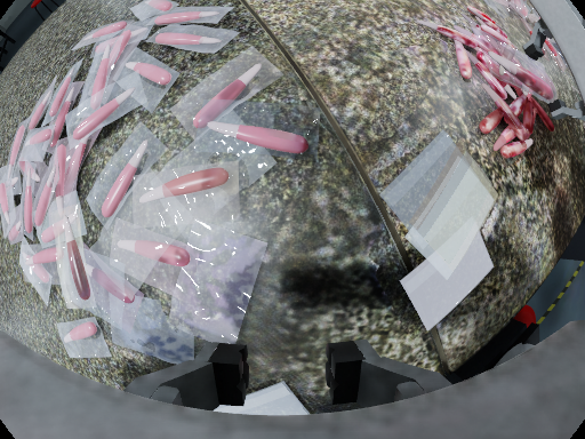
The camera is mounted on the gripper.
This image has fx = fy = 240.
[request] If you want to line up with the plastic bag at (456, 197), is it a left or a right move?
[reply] Right
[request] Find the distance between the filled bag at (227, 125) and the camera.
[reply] 0.208 metres
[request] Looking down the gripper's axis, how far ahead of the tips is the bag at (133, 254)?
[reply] 0.124 metres
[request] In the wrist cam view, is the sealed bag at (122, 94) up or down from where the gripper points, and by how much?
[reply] Up: 0.202 metres
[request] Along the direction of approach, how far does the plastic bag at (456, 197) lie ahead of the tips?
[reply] 0.130 metres
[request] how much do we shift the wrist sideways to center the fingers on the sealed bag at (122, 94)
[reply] Left: 0.191 metres
